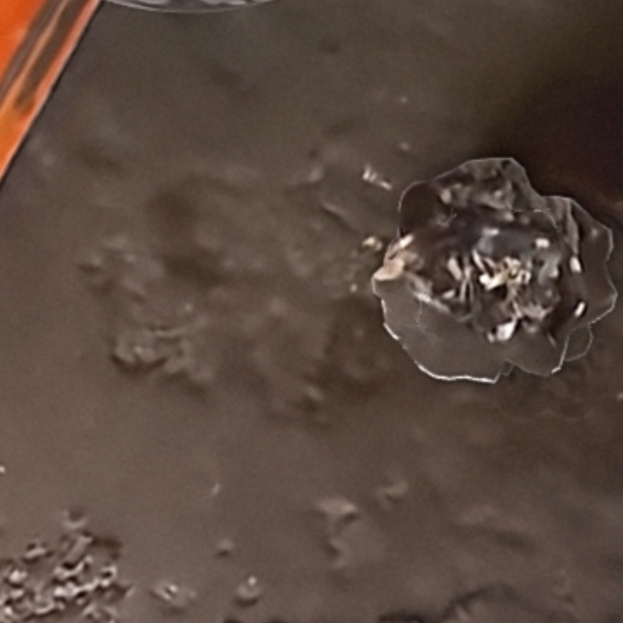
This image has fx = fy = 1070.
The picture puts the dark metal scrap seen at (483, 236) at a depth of 0.499 meters.
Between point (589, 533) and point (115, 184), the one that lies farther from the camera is point (115, 184).
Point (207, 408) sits 0.534 meters from the camera.
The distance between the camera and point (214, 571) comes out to 0.510 meters.
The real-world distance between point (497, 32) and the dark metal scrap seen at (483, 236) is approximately 0.142 meters.
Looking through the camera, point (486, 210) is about 0.500 meters away.
